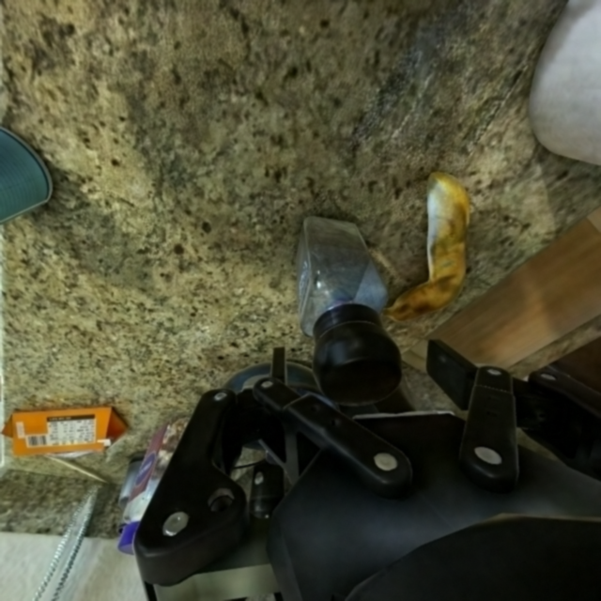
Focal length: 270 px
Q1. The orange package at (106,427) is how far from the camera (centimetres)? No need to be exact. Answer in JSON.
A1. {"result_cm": 46}

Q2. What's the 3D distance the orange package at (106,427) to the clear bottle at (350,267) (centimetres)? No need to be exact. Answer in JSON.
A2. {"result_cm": 51}

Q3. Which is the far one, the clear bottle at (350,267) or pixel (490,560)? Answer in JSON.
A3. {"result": "clear bottle at (350,267)"}

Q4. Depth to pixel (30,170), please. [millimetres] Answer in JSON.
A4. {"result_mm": 212}

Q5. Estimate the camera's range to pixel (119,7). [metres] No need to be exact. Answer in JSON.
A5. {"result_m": 0.17}

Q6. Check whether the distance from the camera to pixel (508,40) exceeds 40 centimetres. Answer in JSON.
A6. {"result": false}

